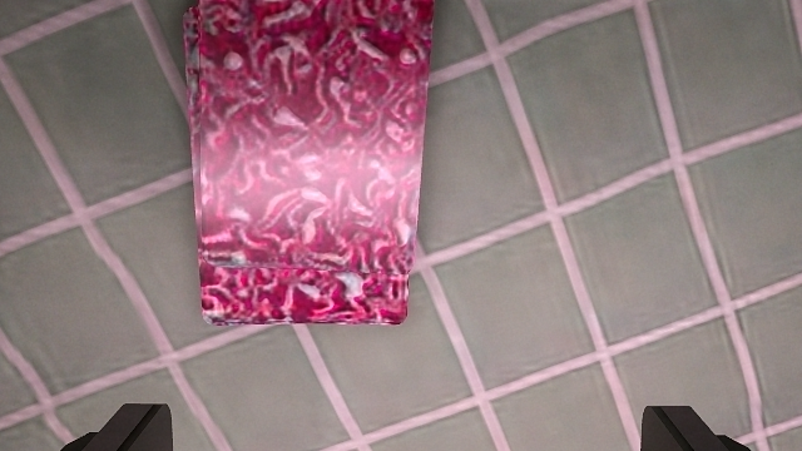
how far left-right is the pink patterned rectangle near (381, 302) relative to the hand
(in mm)
left: 7mm
how far left-right is the point at (219, 213) relative to the hand
(in mm)
left: 49mm
how far left-right is the point at (701, 140) relative to the hand
(in mm)
right: 78mm
how far left-right is the point at (798, 231) relative to the hand
(in mm)
right: 109mm
